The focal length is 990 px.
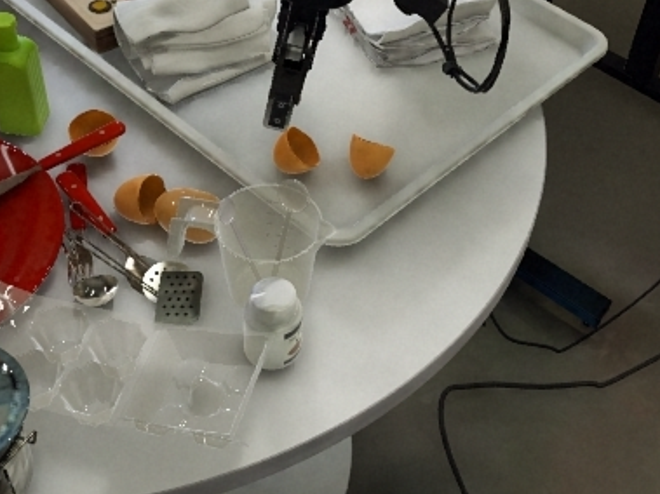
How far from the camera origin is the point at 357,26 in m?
1.07

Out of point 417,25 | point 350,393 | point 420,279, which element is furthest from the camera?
point 417,25

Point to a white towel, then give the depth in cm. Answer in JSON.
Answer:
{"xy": [188, 37], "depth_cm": 98.5}

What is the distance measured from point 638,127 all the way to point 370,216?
1.42m

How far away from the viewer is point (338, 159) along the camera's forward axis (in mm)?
958

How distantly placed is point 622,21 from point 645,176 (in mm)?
557

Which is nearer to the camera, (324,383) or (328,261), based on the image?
(324,383)

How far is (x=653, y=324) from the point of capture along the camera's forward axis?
176.7 centimetres

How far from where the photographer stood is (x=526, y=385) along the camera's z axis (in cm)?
166.3

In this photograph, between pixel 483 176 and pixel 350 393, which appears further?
pixel 483 176

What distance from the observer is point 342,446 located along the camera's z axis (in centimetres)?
157.5

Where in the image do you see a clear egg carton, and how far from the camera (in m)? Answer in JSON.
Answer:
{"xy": [199, 402], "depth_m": 0.748}

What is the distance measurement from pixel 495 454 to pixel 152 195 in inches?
34.76

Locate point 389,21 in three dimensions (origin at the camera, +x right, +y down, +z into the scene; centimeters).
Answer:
(6.4, -24.6, 107.0)

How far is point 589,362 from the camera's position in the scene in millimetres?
1707

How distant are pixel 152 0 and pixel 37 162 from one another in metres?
0.20

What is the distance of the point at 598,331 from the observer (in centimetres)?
175.2

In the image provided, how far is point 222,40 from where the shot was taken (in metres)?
1.00

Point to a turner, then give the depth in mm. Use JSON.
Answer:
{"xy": [171, 310], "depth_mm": 833}

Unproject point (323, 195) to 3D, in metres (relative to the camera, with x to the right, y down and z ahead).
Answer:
(-0.006, -0.048, 0.926)
